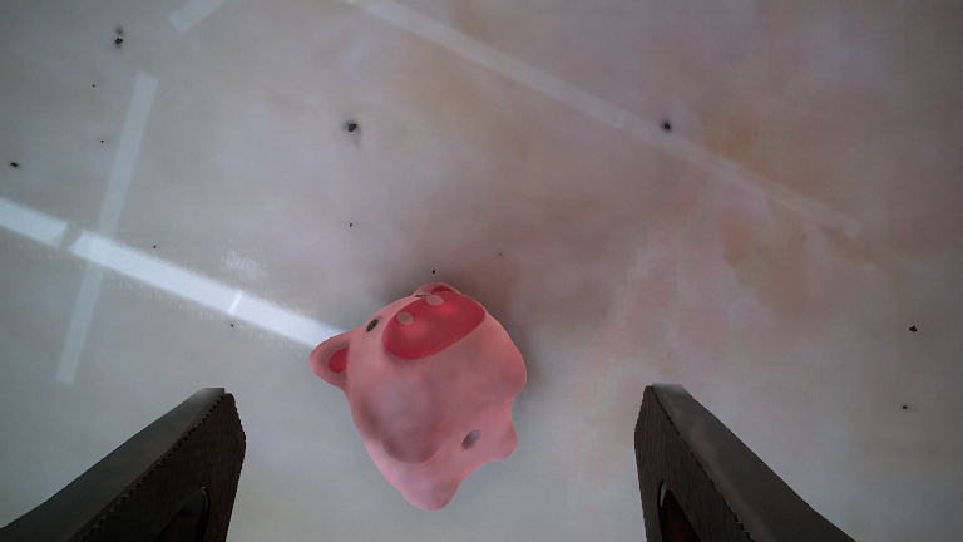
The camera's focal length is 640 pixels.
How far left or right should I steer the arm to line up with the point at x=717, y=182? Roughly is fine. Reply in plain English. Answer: The lateral offset of the point at x=717, y=182 from the gripper fingertips is 5 centimetres to the right.
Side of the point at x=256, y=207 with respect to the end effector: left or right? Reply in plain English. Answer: Relative to the gripper, the point at x=256, y=207 is on the left.
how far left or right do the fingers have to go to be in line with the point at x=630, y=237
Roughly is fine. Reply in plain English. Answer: The left/right displacement of the point at x=630, y=237 relative to the tool tip is 4 centimetres to the right.
